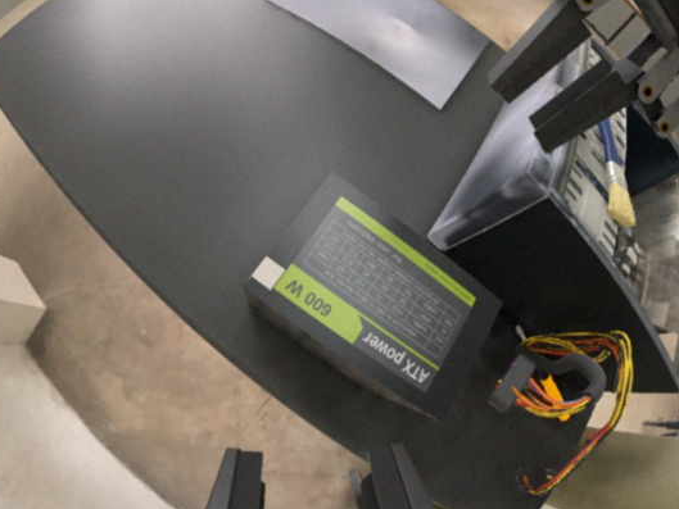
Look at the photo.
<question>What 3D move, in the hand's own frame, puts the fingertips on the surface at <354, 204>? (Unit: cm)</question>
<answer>Right 3.1 centimetres, up 7.9 centimetres, forward 12.3 centimetres.</answer>
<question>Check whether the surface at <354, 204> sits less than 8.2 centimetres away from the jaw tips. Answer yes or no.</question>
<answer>No.</answer>
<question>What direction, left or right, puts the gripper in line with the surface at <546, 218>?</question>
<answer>Right.</answer>
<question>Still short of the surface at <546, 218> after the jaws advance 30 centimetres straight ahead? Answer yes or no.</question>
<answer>No.</answer>
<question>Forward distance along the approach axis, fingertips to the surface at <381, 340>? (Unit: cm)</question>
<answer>8.7 centimetres.</answer>
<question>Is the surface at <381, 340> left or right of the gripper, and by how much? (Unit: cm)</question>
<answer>Right 4.4 centimetres.</answer>
